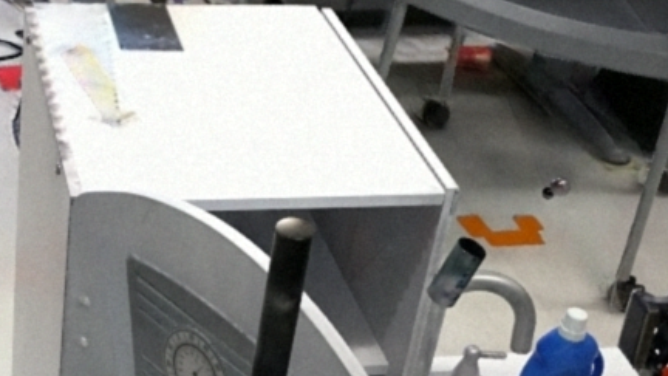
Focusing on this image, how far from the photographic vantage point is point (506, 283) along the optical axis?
119.1cm

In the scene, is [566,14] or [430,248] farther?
[566,14]

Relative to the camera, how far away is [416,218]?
0.917 m

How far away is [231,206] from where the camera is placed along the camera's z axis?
822 mm

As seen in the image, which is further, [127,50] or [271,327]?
[127,50]

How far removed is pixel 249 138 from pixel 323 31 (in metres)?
0.204

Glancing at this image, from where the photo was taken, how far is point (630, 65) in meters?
2.155

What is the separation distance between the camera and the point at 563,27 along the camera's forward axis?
2162mm

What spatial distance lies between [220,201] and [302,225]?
1.056 feet

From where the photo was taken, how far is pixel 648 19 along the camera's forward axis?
2332 millimetres

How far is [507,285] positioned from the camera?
3.908 ft

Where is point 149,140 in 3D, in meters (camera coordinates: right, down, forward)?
(-0.124, -0.032, 0.867)

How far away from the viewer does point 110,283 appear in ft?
2.536

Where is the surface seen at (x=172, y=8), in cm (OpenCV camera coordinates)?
(-13.2, -14.7, 106.3)

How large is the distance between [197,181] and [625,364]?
2.317 ft

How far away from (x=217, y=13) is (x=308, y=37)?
80 mm
